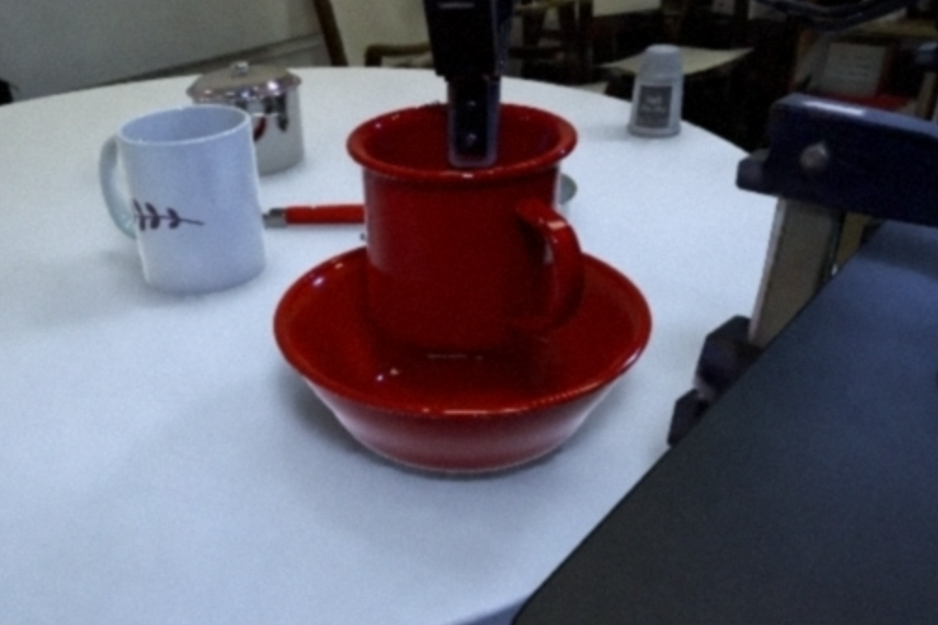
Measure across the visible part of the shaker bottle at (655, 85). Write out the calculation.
True span ≈ 7.7 cm
Edges: (653, 139), (658, 44)
Span in pixels = √((658 - 653)² + (139 - 44)²) = 95 px
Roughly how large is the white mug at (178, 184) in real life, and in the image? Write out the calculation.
True span ≈ 12.5 cm
Edges: (169, 107), (193, 295)
Span in pixels = √((193 - 169)² + (295 - 107)²) = 190 px
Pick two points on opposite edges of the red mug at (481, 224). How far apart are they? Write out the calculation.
True span ≈ 8.1 cm
Edges: (367, 231), (565, 220)
Span in pixels = √((565 - 367)² + (231 - 220)²) = 198 px
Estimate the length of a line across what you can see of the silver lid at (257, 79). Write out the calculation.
True span ≈ 8.7 cm
Edges: (190, 85), (294, 76)
Span in pixels = √((294 - 190)² + (85 - 76)²) = 104 px
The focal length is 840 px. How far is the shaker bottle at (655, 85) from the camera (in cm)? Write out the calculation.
Depth = focal length × true span / span in pixels = 840 × 7.7 / 95 = 68.1 cm
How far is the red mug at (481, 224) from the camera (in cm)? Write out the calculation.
Depth = focal length × true span / span in pixels = 840 × 8.1 / 198 = 34.4 cm
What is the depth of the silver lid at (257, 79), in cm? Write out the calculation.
Depth = focal length × true span / span in pixels = 840 × 8.7 / 104 = 70.3 cm
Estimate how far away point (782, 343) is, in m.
0.222
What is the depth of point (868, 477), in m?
0.175
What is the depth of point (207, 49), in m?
1.914
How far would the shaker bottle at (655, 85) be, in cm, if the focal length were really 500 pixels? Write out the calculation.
Depth = focal length × true span / span in pixels = 500 × 7.7 / 95 = 40.5 cm
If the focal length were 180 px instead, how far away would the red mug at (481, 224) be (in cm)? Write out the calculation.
Depth = focal length × true span / span in pixels = 180 × 8.1 / 198 = 7.4 cm
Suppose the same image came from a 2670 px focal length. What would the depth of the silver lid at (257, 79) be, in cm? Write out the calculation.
Depth = focal length × true span / span in pixels = 2670 × 8.7 / 104 = 223.4 cm
